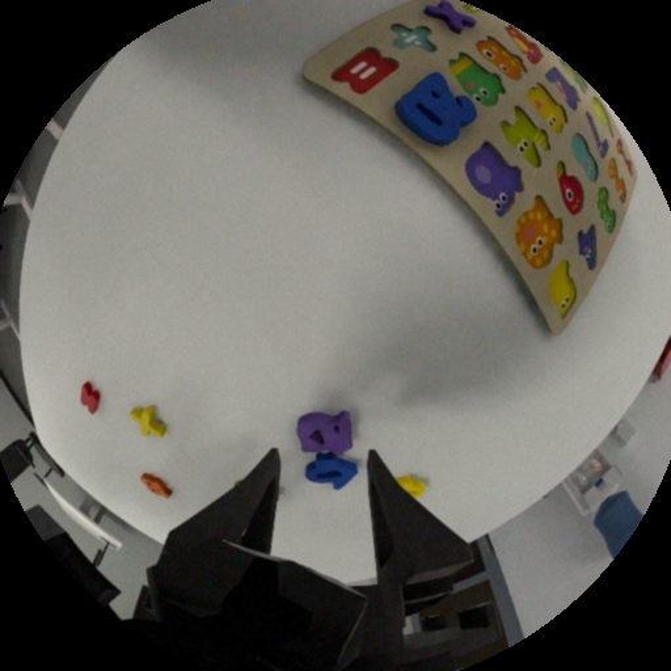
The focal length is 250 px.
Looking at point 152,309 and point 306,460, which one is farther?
point 306,460

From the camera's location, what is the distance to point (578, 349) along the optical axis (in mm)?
137

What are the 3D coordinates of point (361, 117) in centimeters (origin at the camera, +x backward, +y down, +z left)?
(-8.4, -10.3, -1.2)

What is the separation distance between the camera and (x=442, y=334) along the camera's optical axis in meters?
0.128

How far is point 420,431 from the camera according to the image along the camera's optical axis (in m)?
0.157

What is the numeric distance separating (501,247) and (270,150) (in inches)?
4.95

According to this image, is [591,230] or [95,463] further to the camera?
[95,463]

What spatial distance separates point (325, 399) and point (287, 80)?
179 millimetres

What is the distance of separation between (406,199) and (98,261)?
190 millimetres

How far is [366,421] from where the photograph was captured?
150 mm

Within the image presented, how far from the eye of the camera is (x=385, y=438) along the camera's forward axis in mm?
157

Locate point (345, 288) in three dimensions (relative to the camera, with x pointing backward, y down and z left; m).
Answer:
(-0.118, -0.023, -0.005)

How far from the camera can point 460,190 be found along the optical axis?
3.67 inches

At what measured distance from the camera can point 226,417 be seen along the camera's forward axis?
0.148 meters

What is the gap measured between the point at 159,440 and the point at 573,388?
15.08 inches

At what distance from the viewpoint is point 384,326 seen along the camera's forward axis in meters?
0.126

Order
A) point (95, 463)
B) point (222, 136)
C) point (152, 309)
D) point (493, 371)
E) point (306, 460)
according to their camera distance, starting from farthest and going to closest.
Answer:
point (95, 463) > point (306, 460) > point (493, 371) > point (152, 309) > point (222, 136)
